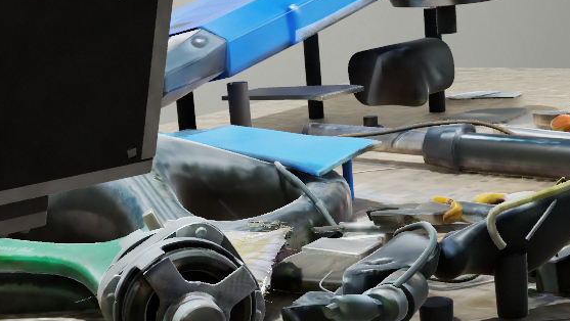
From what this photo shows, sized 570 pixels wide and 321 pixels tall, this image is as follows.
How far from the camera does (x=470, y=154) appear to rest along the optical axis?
1071 millimetres

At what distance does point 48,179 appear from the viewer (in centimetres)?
38.7

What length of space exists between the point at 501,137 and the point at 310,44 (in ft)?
1.51

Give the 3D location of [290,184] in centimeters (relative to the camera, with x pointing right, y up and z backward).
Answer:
(0.4, -2.0, -95.8)

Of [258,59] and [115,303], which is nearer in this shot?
[115,303]

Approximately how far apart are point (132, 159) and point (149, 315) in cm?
20.2

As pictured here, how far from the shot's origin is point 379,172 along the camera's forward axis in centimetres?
112.6

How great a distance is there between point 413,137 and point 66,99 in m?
0.77

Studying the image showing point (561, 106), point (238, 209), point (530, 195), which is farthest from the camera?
point (561, 106)

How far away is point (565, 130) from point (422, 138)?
21.1 centimetres

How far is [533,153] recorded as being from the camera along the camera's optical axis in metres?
1.03

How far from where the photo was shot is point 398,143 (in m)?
1.13

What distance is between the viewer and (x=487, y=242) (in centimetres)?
65.5

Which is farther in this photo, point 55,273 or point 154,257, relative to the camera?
point 55,273

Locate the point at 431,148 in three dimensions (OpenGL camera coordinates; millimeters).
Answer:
(138, 11, -1097)

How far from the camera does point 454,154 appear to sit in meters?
1.08

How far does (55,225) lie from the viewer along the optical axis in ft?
2.86
